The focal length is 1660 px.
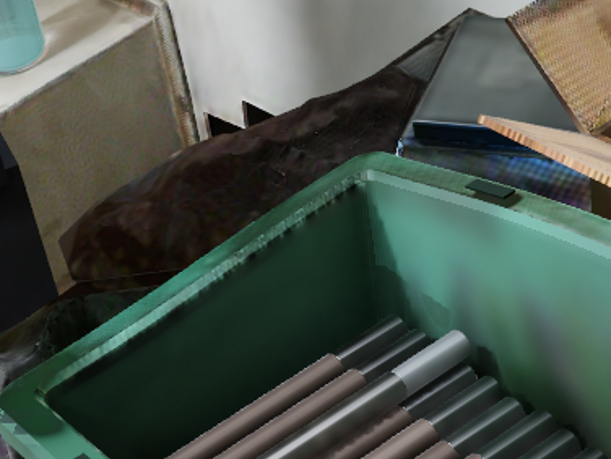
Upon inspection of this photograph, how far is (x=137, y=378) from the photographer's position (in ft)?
2.10

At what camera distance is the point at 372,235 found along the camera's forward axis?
0.69 metres

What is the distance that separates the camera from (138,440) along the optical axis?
65.1 centimetres

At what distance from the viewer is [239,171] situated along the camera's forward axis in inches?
34.28

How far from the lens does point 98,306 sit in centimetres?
77.5

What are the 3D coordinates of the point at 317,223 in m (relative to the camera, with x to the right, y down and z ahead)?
(0.005, -0.002, 0.673)

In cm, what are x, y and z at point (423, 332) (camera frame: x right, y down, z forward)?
(4.7, 4.1, 66.9)

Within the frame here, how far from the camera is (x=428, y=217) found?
0.66 m

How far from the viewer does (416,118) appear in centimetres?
83.6

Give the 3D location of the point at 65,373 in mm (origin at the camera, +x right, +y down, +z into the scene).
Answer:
(-90, 54, 619)

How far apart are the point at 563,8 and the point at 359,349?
6.43 inches

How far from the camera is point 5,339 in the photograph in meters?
0.80

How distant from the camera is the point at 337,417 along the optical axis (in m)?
0.62
